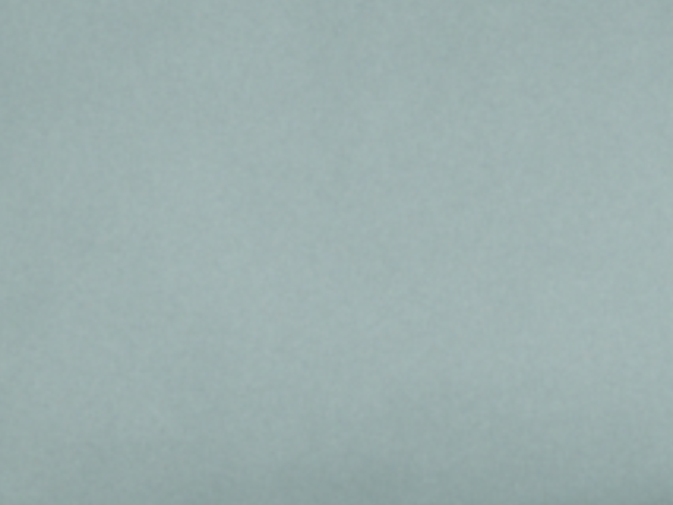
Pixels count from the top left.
what's the real distance the surface at <475, 64> to the surface at <206, 342>
Use cm. 2 cm
Would you say the surface at <165, 7> sits under 20 cm away from the camera? yes
i need the depth for the surface at <150, 386>
Use cm. 11 cm
What's the camera's distance to the surface at <368, 317>, in cm? 11 cm
Estimate the camera's range to the surface at <206, 48>. Use cm. 11 cm
